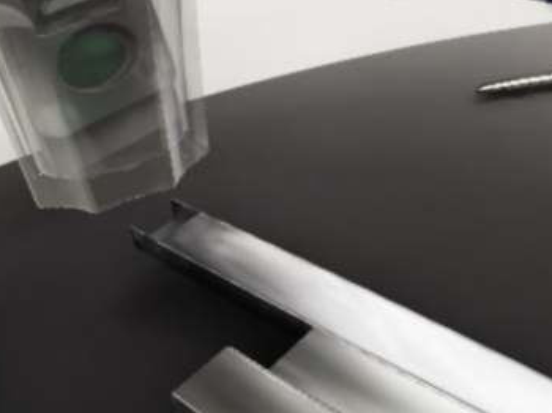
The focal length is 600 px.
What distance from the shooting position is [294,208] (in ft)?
0.503

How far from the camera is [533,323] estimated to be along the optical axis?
108mm

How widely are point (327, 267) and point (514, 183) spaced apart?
66 mm

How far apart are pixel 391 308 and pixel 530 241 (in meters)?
0.051

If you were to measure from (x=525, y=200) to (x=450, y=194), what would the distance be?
0.021 metres

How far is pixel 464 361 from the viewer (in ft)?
0.297

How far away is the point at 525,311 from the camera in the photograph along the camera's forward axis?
0.111 m

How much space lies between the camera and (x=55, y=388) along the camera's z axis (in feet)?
0.355

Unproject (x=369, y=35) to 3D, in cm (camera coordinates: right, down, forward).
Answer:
(4.7, -8.9, 30.0)

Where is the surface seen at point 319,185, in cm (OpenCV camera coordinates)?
(1.2, -0.6, 16.4)

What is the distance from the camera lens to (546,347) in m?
0.102

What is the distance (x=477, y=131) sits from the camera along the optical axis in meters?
0.187

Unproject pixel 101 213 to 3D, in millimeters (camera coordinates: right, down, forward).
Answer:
(-50, 1, 166)

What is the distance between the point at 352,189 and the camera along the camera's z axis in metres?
0.160

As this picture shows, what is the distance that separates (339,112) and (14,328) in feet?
0.428

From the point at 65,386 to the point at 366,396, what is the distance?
0.060m

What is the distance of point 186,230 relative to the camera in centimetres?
12.3
